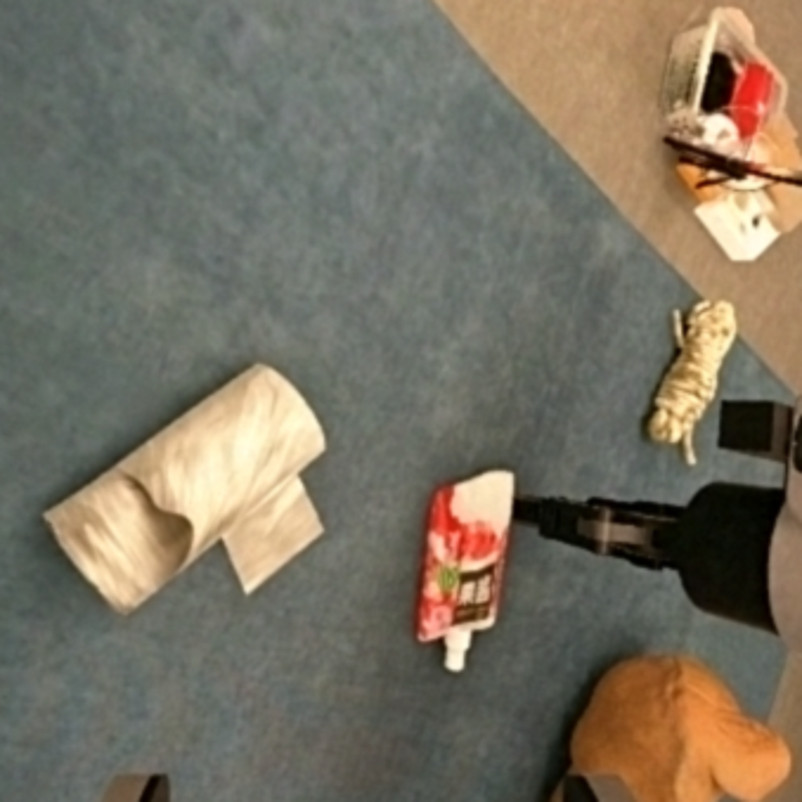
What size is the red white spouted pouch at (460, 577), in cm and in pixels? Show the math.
True size ≈ 13.8 cm
Endpoints: (451, 647), (475, 478)
Apparent size = √((475 - 451)² + (647 - 478)²) = 171 px
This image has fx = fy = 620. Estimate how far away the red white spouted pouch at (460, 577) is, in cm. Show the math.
Depth = focal length · true size / apparent size = 620 · 13.8 / 171 = 50.0 cm
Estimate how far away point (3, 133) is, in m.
0.315
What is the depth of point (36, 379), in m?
0.333
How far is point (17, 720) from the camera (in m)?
0.344
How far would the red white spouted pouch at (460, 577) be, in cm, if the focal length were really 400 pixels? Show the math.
Depth = focal length · true size / apparent size = 400 · 13.8 / 171 = 32.3 cm
